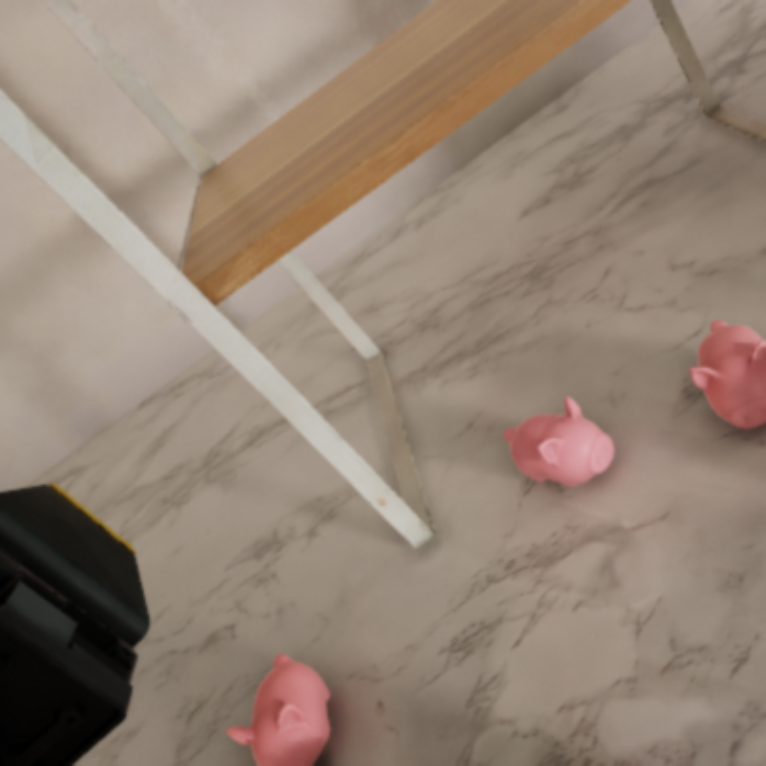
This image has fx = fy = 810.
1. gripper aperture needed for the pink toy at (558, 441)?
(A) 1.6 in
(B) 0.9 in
(A)
